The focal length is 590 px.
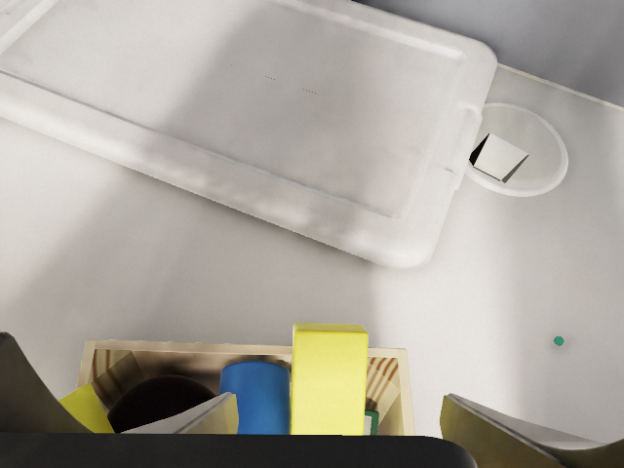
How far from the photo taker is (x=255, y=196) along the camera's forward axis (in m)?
0.339

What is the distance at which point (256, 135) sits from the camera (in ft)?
1.213

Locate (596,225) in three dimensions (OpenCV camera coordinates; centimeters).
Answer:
(17.8, -0.5, 36.6)

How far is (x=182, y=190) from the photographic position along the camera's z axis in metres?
0.354

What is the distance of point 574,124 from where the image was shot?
41.3cm

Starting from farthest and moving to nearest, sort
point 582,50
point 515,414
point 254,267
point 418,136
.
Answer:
point 582,50
point 418,136
point 254,267
point 515,414

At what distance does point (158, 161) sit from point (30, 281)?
97 millimetres

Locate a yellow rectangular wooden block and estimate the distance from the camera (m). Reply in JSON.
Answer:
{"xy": [318, 354], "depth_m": 0.226}

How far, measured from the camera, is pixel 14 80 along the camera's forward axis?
372 mm

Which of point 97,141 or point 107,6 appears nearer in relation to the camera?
point 97,141

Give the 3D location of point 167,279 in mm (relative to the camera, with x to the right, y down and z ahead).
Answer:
(-80, 25, 322)

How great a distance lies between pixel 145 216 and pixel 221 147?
0.063 m

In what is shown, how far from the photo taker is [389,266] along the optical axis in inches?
13.20

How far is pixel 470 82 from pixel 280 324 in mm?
216

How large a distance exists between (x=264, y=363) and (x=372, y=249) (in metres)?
0.116

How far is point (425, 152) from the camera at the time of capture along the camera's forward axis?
36.9 cm

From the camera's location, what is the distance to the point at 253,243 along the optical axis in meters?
0.339

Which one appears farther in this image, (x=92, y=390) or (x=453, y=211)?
(x=453, y=211)
